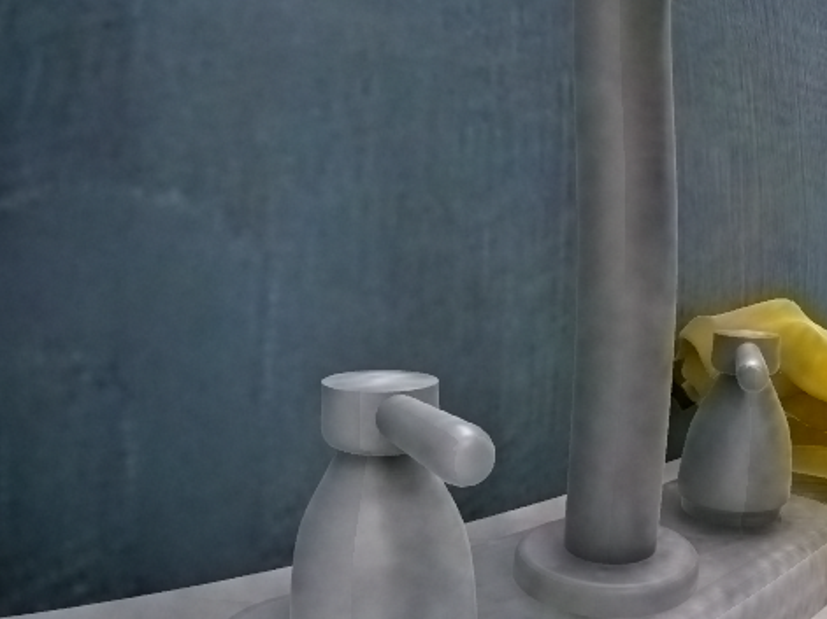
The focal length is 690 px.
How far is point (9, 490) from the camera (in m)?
0.130
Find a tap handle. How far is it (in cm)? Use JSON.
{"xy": [345, 618], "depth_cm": 8.8}
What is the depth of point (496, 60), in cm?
18.3
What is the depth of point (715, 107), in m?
0.240
